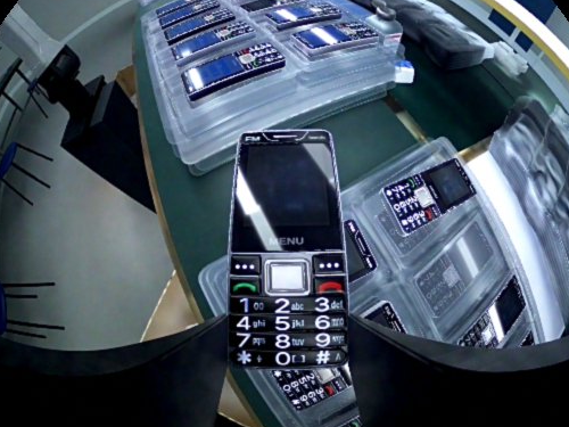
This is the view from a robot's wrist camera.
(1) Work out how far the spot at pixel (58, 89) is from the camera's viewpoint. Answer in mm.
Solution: 247 millimetres
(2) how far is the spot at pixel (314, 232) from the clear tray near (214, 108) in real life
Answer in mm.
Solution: 170 millimetres
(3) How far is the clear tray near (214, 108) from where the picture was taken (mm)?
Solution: 204 millimetres
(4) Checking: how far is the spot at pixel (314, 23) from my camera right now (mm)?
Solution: 275 millimetres
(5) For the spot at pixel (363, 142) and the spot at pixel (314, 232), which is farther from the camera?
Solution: the spot at pixel (363, 142)
